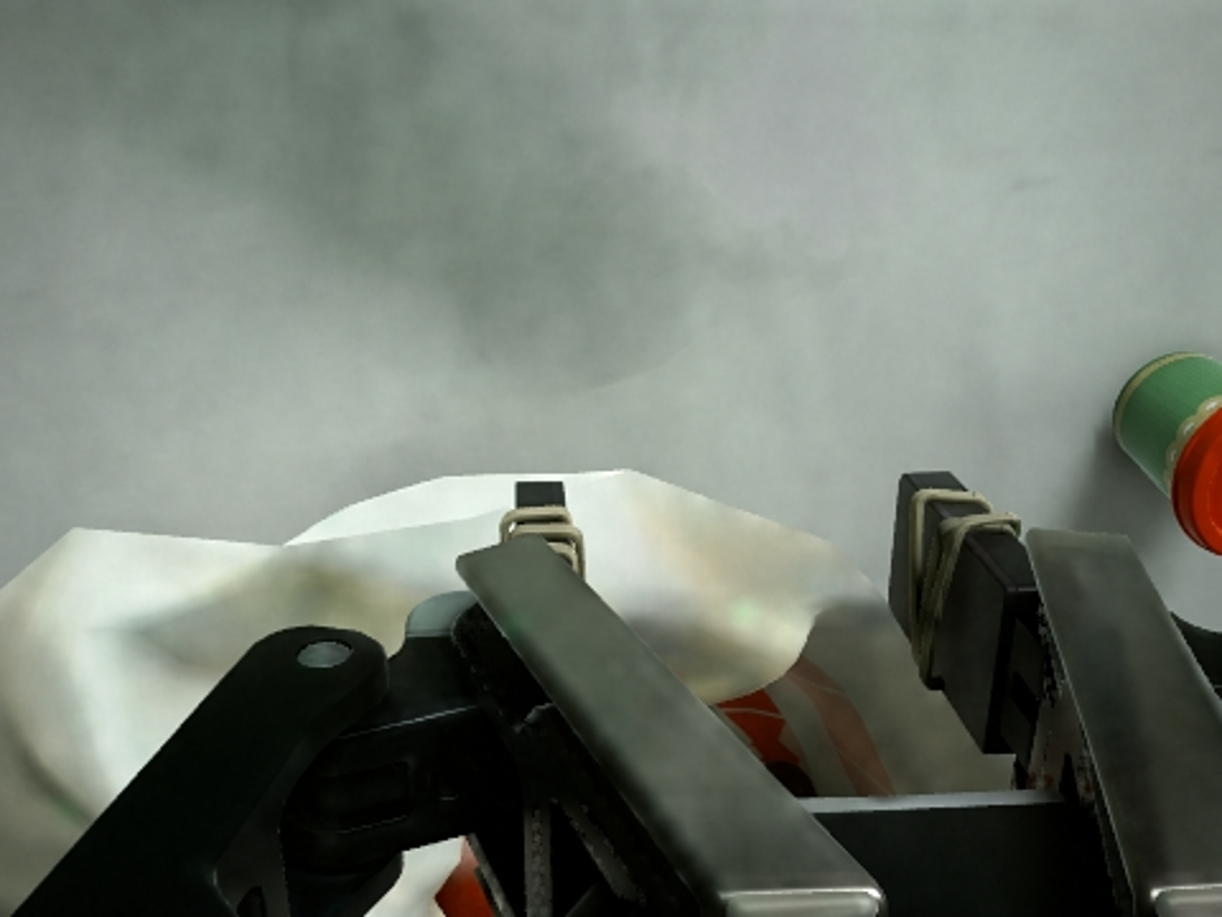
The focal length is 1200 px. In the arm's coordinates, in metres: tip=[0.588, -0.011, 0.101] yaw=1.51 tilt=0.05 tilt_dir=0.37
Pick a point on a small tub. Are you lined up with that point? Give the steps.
Small tub: pixel (1159, 426)
Going straight down, the gripper lands at: (599, 236)
Gap right in the picture ≈ 0.156 m
Gap up in the picture ≈ -0.053 m
Picture right, in the arm's axes = (cos(yaw), sin(yaw)) = (cos(1.51), sin(1.51)) = (0.061, 0.998)
Picture up, in the arm's axes = (-sin(yaw), cos(yaw)) = (-0.998, 0.061)
Move = gap right × picture right + gap up × picture up = 0.156 × (0.061, 0.998) + (-0.053) × (-0.998, 0.061) = (0.062, 0.152) m
Goal = tip + move = (0.588, -0.011) + (0.062, 0.152) = (0.650, 0.141) m
Length of the move = √(0.062² + 0.152²) = 0.164 m
Lined up (within 0.02 m)? 0.164 ≥ 0.02, so no
